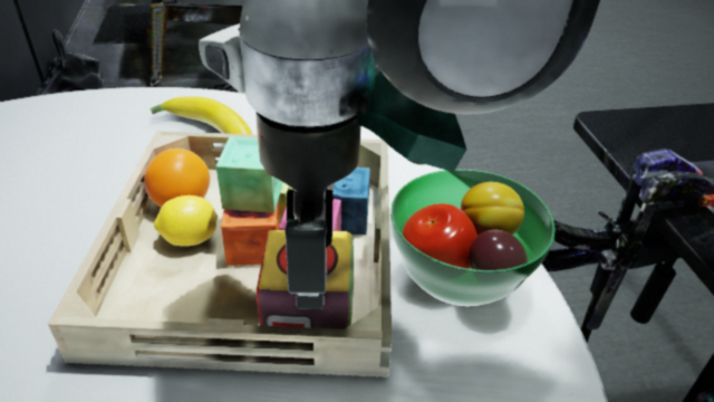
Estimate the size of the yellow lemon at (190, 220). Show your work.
Real size: about 6.2 cm
Edge pixels: (155, 220), (217, 220)
Apparent size = 217 - 155 = 62 px
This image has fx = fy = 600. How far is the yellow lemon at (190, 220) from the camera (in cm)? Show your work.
Distance = focal length * real size / apparent size = 600 * 6.2 / 62 = 60.0 cm
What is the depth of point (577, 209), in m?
1.901
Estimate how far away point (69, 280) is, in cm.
59.7
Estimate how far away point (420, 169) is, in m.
0.765
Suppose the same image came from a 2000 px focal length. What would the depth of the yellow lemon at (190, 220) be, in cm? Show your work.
Distance = focal length * real size / apparent size = 2000 * 6.2 / 62 = 200.0 cm
